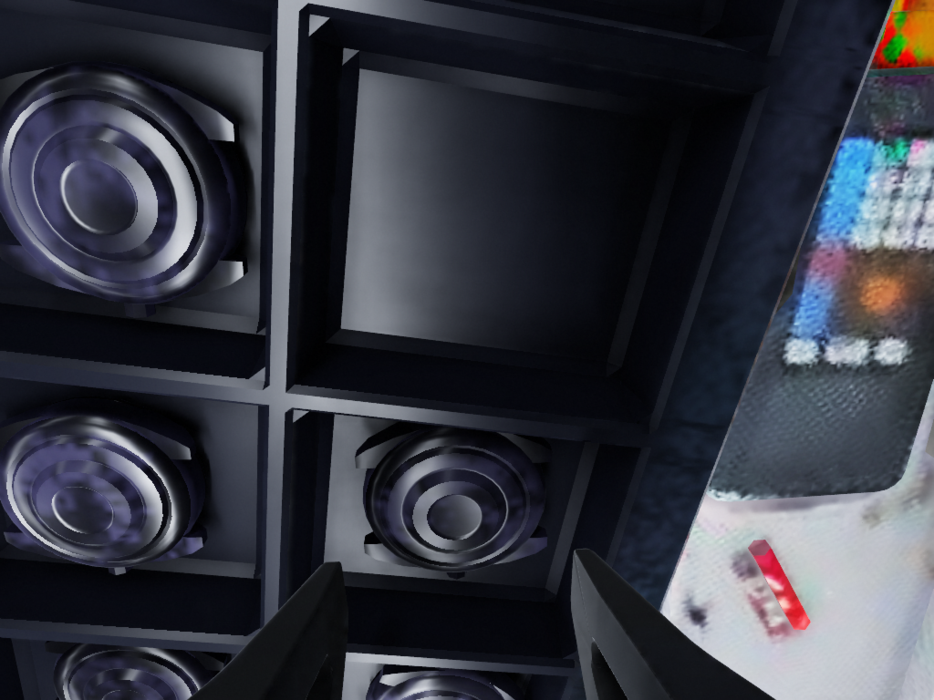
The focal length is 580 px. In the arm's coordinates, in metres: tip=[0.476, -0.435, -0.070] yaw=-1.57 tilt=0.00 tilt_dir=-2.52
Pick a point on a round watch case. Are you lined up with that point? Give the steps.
Round watch case: pixel (85, 150)
Going straight down, the gripper lands at: (456, 516)
Offset right in the picture ≈ -0.055 m
Offset up in the picture ≈ 0.074 m
Picture right, in the arm's axes = (cos(yaw), sin(yaw)) = (cos(-1.57), sin(-1.57)) = (0.001, -1.000)
Picture up, in the arm's axes = (-sin(yaw), cos(yaw)) = (1.000, 0.001)
Move = offset right * picture right + offset up * picture up = -0.055 * (0.001, -1.000) + 0.074 * (1.000, 0.001) = (0.074, 0.055) m
New position = tip + move = (0.476, -0.435) + (0.074, 0.055) = (0.550, -0.380) m
Distance to move = sqrt(0.074^2 + 0.055^2) = 0.092 m
Lined up (within 0.02 m)? 0.092 >= 0.02, so no
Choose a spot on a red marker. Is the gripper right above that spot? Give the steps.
Red marker: pixel (784, 597)
Going straight down, the gripper lands at: (456, 516)
Offset right in the picture ≈ 0.215 m
Offset up in the picture ≈ -0.227 m
Picture right, in the arm's axes = (cos(yaw), sin(yaw)) = (cos(-1.57), sin(-1.57)) = (0.001, -1.000)
Picture up, in the arm's axes = (-sin(yaw), cos(yaw)) = (1.000, 0.001)
Move = offset right * picture right + offset up * picture up = 0.215 * (0.001, -1.000) + (-0.227) * (1.000, 0.001) = (-0.227, -0.215) m
New position = tip + move = (0.476, -0.435) + (-0.227, -0.215) = (0.249, -0.650) m
Distance to move = sqrt((-0.227)^2 + (-0.215)^2) = 0.313 m
Lined up (within 0.02 m)? 0.313 >= 0.02, so no
